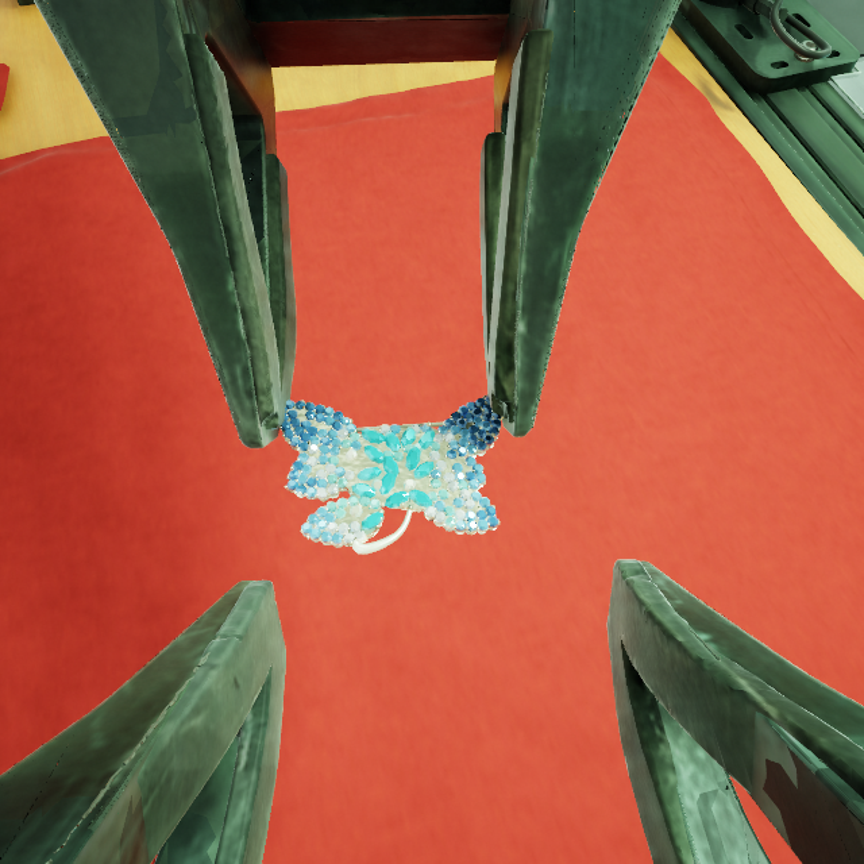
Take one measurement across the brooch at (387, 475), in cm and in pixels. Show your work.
True span ≈ 3.4 cm
Edges: (287, 478), (484, 474)
Span in pixels = √((484 - 287)² + (478 - 474)²) = 197 px
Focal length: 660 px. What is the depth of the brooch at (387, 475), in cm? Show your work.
Depth = focal length × true span / span in pixels = 660 × 3.4 / 197 = 11.4 cm
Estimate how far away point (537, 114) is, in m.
0.085
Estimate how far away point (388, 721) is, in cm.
21.9
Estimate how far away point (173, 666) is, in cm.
6.9
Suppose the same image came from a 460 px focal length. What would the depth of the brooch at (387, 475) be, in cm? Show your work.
Depth = focal length × true span / span in pixels = 460 × 3.4 / 197 = 7.9 cm
